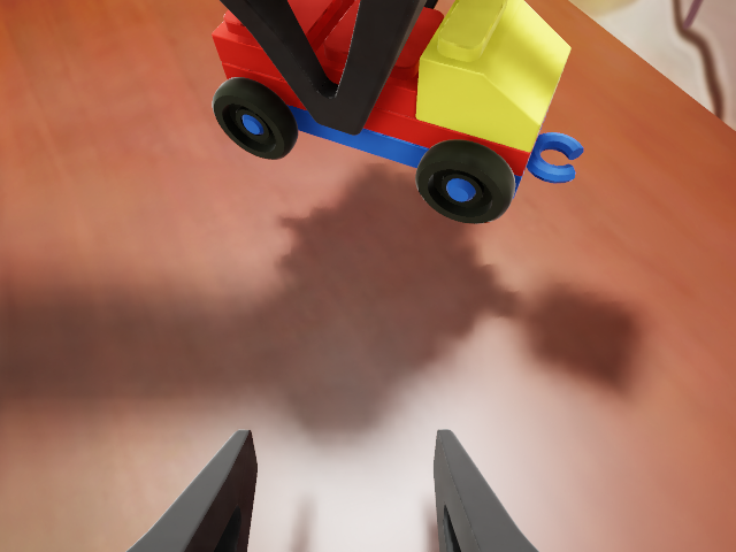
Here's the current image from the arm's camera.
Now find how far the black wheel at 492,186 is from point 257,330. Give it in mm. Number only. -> 133
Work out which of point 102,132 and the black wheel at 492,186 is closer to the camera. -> black wheel at 492,186
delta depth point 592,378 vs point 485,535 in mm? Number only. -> 129
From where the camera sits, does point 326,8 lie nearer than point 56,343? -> Yes.
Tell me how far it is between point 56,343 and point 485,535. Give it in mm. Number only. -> 217
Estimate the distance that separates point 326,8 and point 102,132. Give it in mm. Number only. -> 206
